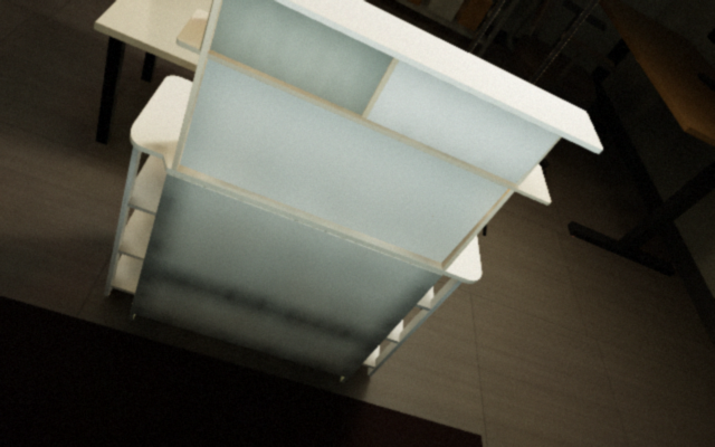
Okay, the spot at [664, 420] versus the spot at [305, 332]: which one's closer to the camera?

The spot at [305, 332].

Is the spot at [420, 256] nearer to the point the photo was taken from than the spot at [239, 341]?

Yes.

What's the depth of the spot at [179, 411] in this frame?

1.3 m.

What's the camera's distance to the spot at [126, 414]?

1.2 m.

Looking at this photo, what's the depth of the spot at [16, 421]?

1.1 m.

